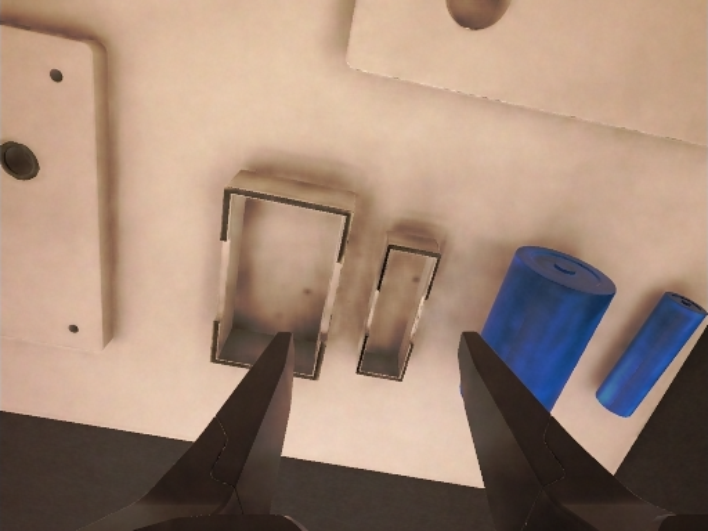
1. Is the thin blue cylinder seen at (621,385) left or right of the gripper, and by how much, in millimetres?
right: 95 millimetres
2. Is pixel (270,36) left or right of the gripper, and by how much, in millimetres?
left: 31 millimetres
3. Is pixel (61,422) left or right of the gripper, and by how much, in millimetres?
left: 141 millimetres
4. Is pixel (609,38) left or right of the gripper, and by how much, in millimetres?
right: 62 millimetres
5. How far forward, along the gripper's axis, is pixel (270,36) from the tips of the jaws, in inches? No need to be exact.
2 inches
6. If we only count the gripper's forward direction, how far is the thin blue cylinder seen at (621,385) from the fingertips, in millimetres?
19 millimetres
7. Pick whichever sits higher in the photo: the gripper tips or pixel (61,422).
the gripper tips
